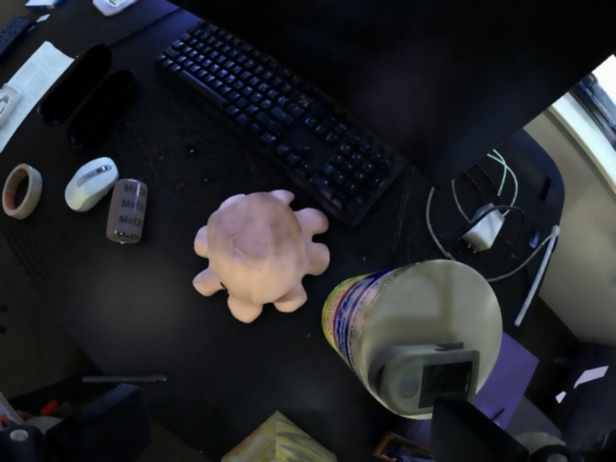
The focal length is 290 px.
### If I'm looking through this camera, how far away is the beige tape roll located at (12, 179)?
33.7 centimetres

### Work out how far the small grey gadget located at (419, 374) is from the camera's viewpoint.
12.7 centimetres

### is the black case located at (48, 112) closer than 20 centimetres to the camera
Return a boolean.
False

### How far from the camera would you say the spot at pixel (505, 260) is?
40.9 centimetres

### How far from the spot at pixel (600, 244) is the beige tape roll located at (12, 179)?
148.2 centimetres

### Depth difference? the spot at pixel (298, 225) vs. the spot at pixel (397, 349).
16.4 centimetres

